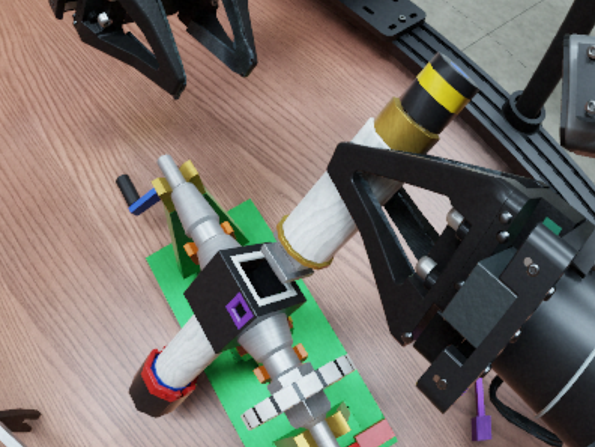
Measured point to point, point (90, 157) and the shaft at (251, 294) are 0.343m apart.
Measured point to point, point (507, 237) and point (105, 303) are 0.385m apart.
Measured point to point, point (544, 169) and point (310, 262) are 0.341m apart.
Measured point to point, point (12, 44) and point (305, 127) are 0.446m apart.
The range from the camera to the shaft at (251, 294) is 0.232m.
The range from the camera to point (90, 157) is 0.486m.
